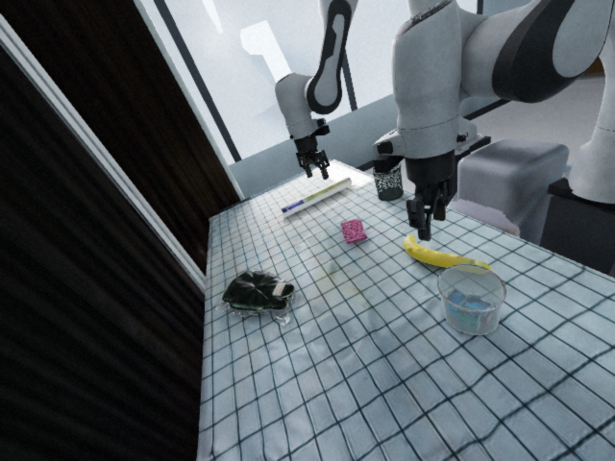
The yellow banana at x=444, y=262 has a depth from the camera of 50.4cm.
The range offset of the black mesh pen holder at x=384, y=196 beyond the black gloves at x=253, y=292 is 17.3cm.
As for the spot at x=88, y=336 and the clear container at x=455, y=317, the farther away is the spot at x=88, y=336.
In the depth comparison of the spot at x=411, y=10 and the spot at x=38, y=377, the closer one is the spot at x=38, y=377.
From where the picture was taken, the spot at x=511, y=162 is about 69.8cm away.
The distance from the camera to the spot at x=440, y=245 is 57.5cm.
